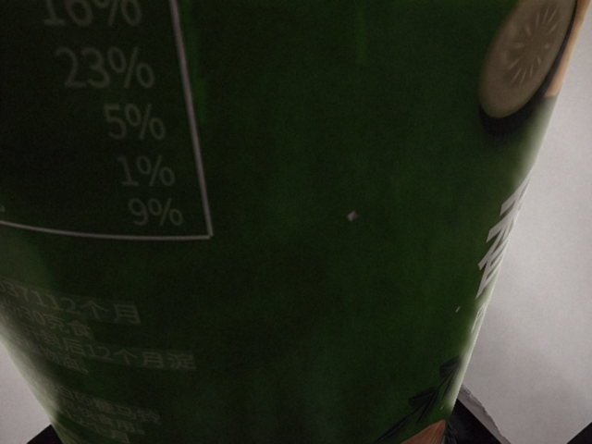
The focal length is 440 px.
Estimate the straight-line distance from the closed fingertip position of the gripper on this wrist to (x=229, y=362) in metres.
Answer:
0.08

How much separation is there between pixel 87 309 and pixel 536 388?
0.628ft

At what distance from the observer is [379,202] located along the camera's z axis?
2.6 centimetres

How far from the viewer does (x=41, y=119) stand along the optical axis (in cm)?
2.1

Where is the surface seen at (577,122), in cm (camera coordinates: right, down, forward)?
(10.7, -3.8, 16.7)

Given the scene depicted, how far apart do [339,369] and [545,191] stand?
16.5 cm

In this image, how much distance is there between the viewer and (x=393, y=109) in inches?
0.89

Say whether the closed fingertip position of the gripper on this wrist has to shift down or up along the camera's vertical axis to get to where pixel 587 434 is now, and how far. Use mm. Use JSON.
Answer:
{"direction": "down", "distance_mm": 371}

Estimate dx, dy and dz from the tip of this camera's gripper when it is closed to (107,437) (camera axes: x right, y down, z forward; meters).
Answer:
(-0.012, -0.020, -0.065)

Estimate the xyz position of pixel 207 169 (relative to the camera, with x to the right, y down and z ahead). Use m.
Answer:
(-0.004, -0.003, 0.022)

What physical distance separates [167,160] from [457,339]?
0.03 m

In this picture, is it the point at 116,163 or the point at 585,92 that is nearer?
the point at 116,163

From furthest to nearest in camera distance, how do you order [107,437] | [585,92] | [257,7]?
[585,92] → [107,437] → [257,7]

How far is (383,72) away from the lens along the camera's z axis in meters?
0.02

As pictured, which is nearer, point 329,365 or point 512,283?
point 329,365

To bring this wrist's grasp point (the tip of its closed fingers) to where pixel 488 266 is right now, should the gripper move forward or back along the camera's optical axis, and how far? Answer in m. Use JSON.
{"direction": "back", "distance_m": 0.066}

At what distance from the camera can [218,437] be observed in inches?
1.44

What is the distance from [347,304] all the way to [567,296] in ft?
0.58

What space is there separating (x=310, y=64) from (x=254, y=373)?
2.2 centimetres

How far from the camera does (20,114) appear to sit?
0.069 ft

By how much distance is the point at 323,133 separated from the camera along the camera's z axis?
0.86 inches

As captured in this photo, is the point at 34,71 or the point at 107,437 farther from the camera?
the point at 107,437

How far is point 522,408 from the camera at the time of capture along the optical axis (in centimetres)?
17.5

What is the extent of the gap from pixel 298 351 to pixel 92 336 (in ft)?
0.05

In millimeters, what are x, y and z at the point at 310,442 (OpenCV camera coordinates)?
(1, 20, 39)

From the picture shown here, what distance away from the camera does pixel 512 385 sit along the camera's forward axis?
17.4cm

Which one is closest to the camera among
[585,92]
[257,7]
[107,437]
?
[257,7]
